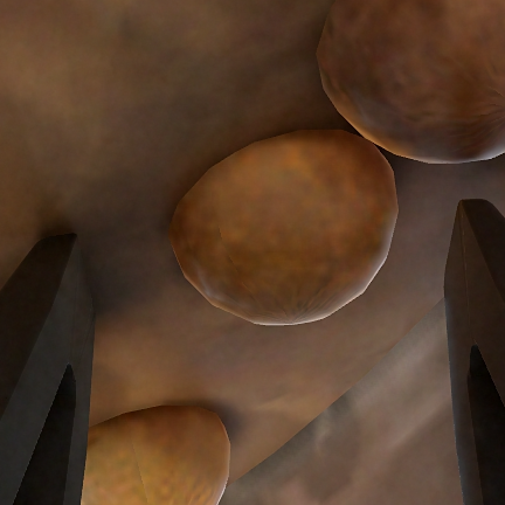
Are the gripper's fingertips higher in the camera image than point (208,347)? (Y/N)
Y
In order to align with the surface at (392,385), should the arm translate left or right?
right
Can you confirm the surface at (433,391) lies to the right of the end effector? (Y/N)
Y
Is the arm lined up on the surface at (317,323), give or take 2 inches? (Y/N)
Y
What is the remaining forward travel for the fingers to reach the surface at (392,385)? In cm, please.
about 1.1 centimeters
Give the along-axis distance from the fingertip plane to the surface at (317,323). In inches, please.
about 0.3 inches
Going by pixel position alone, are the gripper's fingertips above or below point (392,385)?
above
